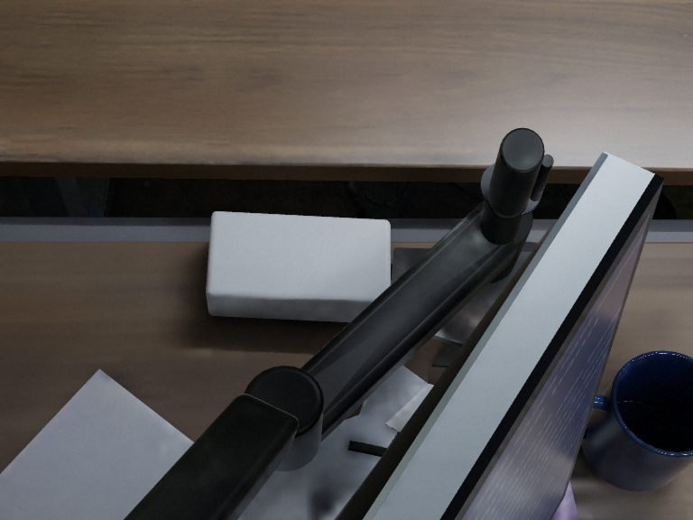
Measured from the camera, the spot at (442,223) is 98.3 cm away.
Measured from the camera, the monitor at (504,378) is 40.3 cm away.
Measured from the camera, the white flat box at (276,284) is 89.8 cm away.
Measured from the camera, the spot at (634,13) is 102.2 cm away.
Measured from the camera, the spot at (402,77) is 98.0 cm away.
